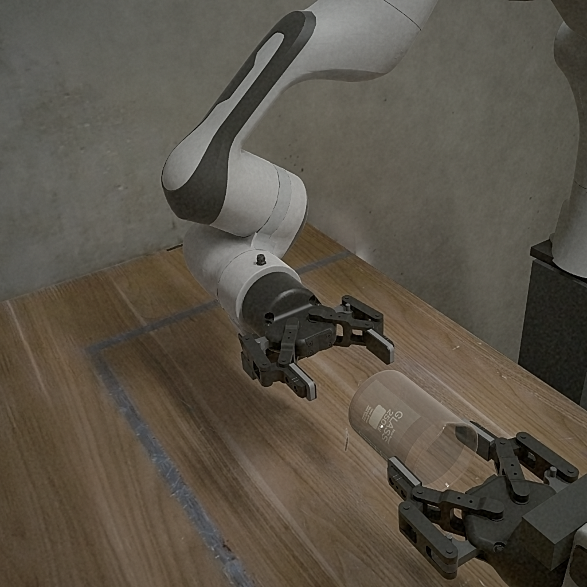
Work out whether the spot at (x=278, y=558) or the spot at (x=464, y=46) is the more distant one. spot at (x=464, y=46)
Give the depth of the spot at (x=385, y=45) relative to the camera. Report lengths in inches. No need to be exact. 28
How far away does the translucent beaker @ (x=435, y=447) sit from the point where this was shot (inches)? No need to be exact. 24
What's the distance to the spot at (x=397, y=501) from the camera position (inches)? No need to be exact. 29
Let me know the depth of the spot at (x=276, y=454). Report lengths in inches. No need to be exact. 32
What distance is the spot at (x=256, y=39) from the camera at (inches)? No need to be exact. 47
What's the range from the camera to the spot at (x=54, y=321) (inches)? No need to be exact. 43
